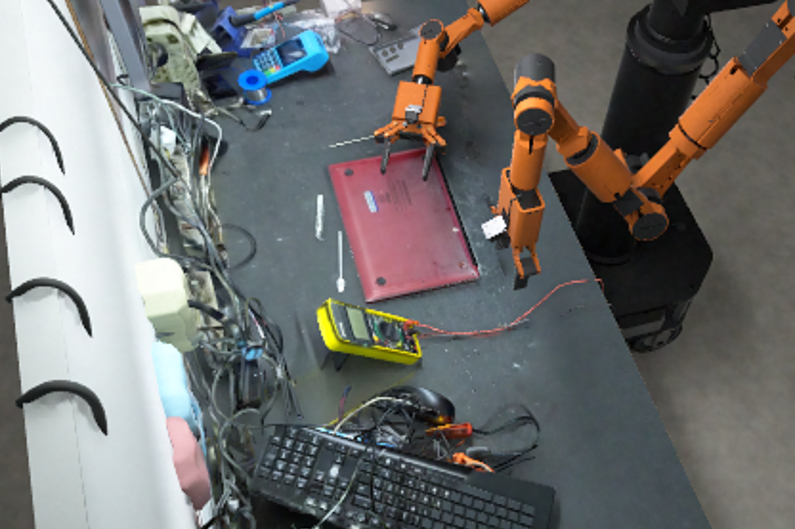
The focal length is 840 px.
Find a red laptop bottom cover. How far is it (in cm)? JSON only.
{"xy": [392, 228], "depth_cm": 164.8}
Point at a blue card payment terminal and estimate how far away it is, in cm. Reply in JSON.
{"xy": [312, 44], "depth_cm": 180.1}
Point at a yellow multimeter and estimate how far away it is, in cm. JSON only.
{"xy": [356, 331], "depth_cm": 141.5}
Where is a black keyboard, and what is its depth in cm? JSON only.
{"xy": [480, 510], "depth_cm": 134.6}
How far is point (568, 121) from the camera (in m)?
1.121
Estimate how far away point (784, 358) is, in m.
2.490
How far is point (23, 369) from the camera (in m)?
0.700
